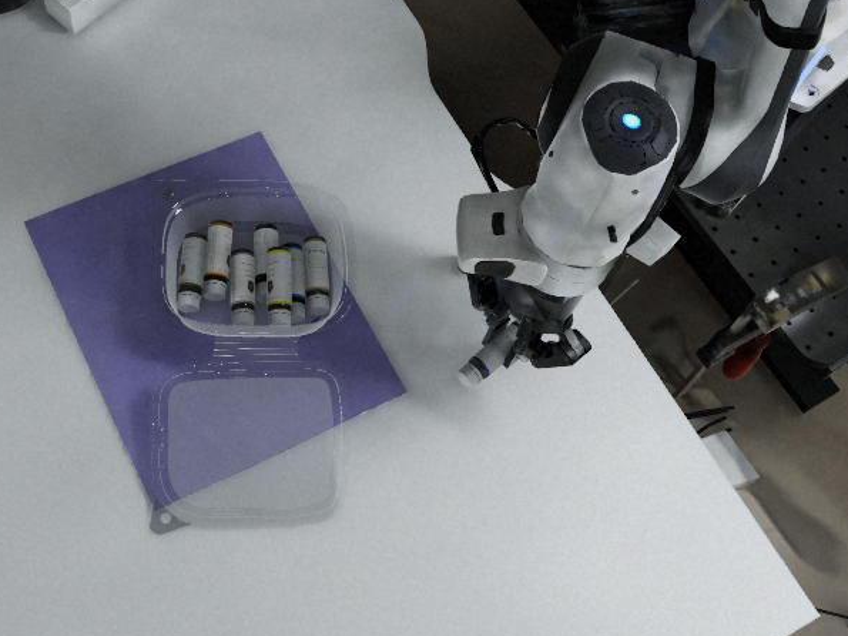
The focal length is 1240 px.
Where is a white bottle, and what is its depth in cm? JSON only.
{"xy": [277, 295], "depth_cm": 117.2}
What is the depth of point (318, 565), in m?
1.107
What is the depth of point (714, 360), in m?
1.296
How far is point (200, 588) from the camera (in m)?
1.089
